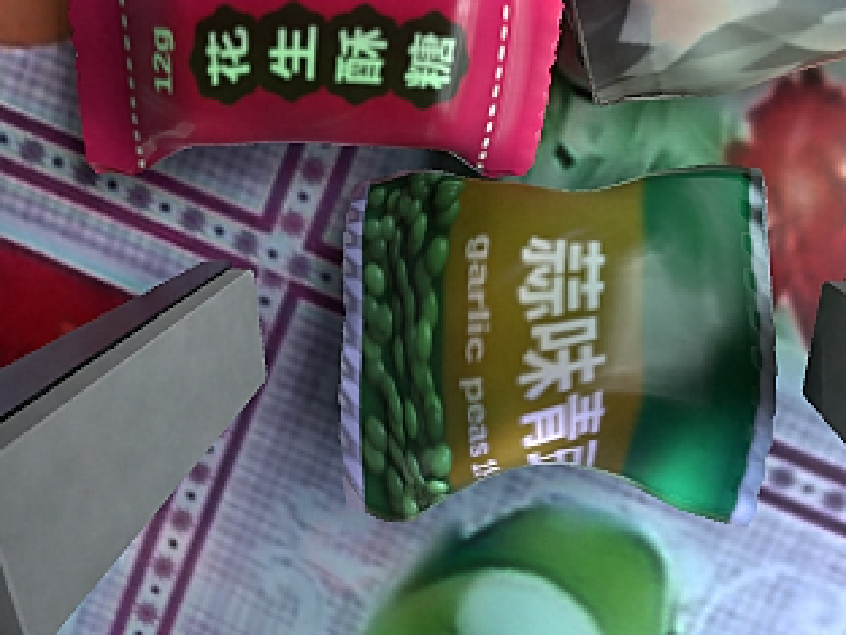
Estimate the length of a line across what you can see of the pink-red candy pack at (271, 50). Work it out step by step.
True size ≈ 7.1 cm
Edge pixels: (73, 44), (553, 59)
Size in the image = sqrt((553 - 73)^2 + (59 - 44)^2) = 480 px
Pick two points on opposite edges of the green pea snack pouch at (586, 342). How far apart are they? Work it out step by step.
True size ≈ 6.1 cm
Edge pixels: (343, 339), (775, 346)
Size in the image = sqrt((775 - 343)^2 + (346 - 339)^2) = 432 px
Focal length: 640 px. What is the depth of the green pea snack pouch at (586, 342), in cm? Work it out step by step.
Depth = focal length * true size / size in the image = 640 * 6.1 / 432 = 9.0 cm
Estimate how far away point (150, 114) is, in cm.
9.3
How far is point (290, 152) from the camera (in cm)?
10.3
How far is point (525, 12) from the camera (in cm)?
8.8
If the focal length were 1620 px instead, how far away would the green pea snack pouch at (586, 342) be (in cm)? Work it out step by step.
Depth = focal length * true size / size in the image = 1620 * 6.1 / 432 = 22.9 cm
